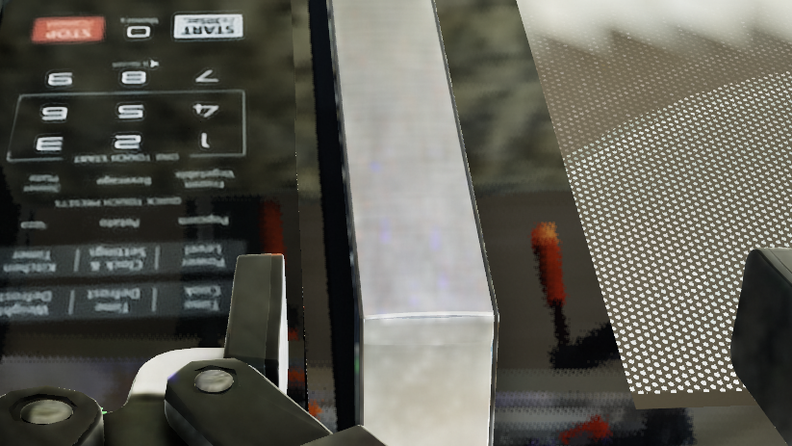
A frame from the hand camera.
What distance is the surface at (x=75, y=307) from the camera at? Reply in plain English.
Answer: The estimated depth of the surface at (x=75, y=307) from the camera is 22.8 centimetres.
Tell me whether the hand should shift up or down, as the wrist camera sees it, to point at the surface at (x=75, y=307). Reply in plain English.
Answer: The gripper, to aim squarely at the surface at (x=75, y=307), must move in the image down.
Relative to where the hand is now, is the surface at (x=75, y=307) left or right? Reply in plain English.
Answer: In this image, the surface at (x=75, y=307) sits on the gripper's left.
